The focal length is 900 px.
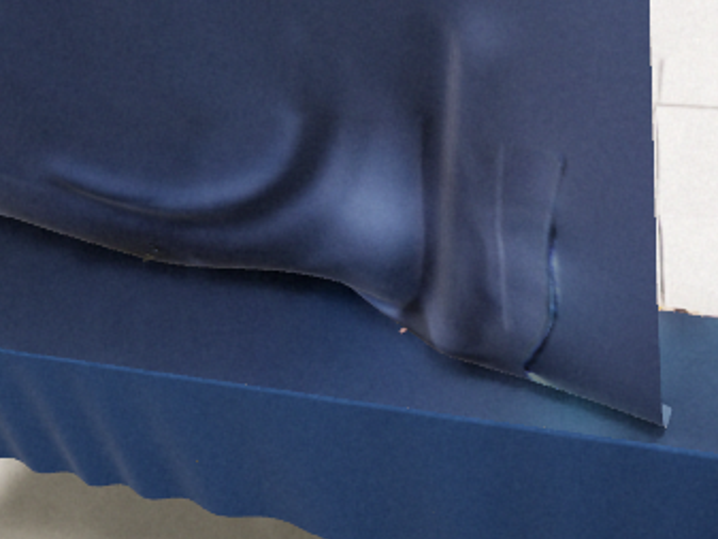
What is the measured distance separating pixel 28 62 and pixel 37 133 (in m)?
0.137

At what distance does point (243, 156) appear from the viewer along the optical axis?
3.428ft

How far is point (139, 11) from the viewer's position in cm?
91.5

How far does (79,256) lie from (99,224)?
0.598 ft

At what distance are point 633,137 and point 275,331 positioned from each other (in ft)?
1.908

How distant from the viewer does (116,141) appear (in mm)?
1113

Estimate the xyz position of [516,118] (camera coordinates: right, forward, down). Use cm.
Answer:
(13.2, 76.6, -12.7)

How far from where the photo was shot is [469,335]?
0.942 meters

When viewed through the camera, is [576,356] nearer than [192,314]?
Yes

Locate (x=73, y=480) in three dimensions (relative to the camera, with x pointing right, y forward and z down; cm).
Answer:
(-67.1, 208.8, 49.6)

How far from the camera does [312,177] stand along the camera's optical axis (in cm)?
103.5

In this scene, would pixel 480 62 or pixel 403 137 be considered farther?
pixel 403 137

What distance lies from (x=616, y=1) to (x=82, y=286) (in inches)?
37.18

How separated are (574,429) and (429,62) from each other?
390 mm

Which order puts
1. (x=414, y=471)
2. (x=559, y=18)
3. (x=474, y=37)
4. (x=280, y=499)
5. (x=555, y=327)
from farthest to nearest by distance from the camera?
(x=280, y=499) → (x=414, y=471) → (x=555, y=327) → (x=474, y=37) → (x=559, y=18)

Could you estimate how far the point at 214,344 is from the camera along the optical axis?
115.8 cm

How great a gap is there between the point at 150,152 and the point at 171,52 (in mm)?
182

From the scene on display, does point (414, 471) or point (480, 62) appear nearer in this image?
point (480, 62)

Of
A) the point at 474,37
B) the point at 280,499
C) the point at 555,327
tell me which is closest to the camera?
the point at 474,37

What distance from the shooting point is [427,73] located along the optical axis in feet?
2.753

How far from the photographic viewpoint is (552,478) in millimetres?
954

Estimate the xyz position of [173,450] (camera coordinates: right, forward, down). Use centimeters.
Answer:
(-25.5, 122.9, 24.9)

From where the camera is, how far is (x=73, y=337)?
1242mm
